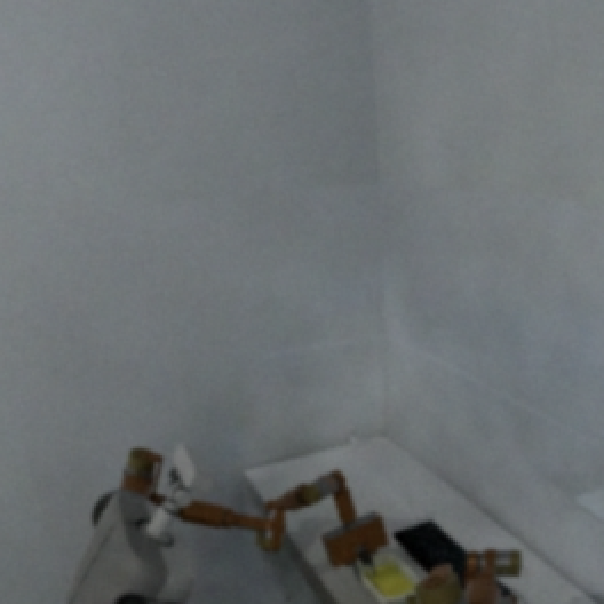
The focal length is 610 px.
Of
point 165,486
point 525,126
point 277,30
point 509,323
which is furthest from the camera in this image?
point 165,486

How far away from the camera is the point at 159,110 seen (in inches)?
72.91

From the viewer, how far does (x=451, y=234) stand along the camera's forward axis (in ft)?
5.994

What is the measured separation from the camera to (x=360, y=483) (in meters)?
2.047

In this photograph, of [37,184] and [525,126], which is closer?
[525,126]

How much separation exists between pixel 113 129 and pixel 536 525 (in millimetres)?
1739

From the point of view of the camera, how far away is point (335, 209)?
7.036ft

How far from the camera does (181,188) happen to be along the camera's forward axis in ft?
6.326

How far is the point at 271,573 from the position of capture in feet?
7.664

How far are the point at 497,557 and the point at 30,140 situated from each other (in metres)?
1.689

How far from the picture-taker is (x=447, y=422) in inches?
77.83

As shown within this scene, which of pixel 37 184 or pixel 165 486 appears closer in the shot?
pixel 37 184

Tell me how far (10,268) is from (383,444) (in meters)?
1.518

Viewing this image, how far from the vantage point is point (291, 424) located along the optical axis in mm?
2240

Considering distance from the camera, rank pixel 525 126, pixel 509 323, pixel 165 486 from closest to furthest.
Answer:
pixel 525 126
pixel 509 323
pixel 165 486

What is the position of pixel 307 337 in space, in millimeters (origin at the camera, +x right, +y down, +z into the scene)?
(21, 128, 2198)

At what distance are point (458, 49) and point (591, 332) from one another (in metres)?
0.890

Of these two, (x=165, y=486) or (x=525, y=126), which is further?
(x=165, y=486)

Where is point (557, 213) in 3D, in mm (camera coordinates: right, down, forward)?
(614, -237, 1400)

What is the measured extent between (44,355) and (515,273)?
4.743 ft

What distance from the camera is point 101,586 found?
1020 mm

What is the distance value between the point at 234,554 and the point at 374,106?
1791mm

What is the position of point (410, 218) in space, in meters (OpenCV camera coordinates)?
(0.362, -0.289, 2.033)
